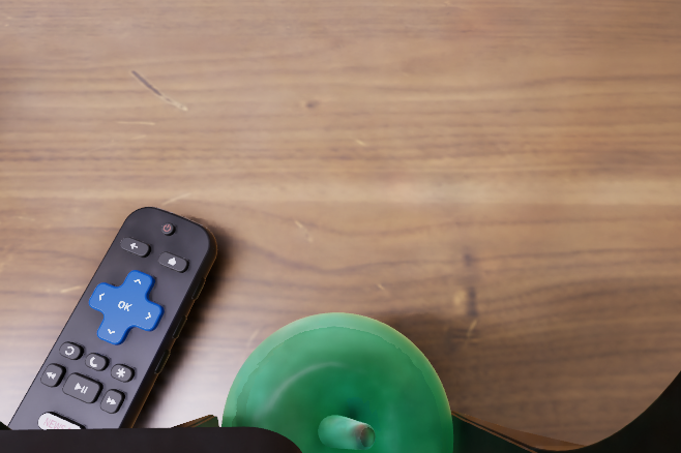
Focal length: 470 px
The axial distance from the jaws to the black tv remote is 3.8cm.
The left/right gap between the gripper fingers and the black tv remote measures 8.1cm to the left.
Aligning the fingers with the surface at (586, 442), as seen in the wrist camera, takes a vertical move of 4.0cm down.
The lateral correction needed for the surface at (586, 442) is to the right.
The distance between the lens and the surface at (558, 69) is 24.9cm.
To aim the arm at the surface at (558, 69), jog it 12.0cm to the right and 8.8cm up.
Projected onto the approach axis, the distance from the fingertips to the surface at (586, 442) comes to 2.3cm.
